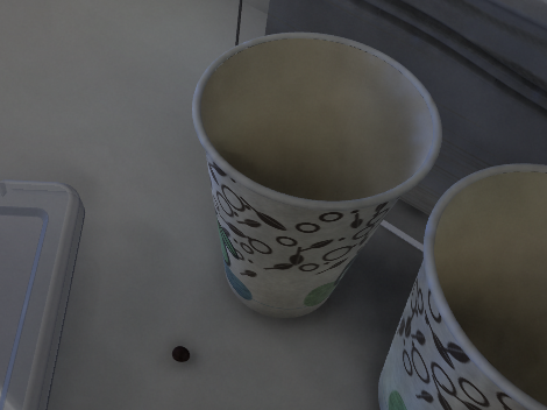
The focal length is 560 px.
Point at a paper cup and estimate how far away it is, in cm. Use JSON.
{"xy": [297, 122], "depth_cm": 25.9}
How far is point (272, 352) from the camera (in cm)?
26.2
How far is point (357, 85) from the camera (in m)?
0.235
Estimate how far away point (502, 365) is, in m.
0.250
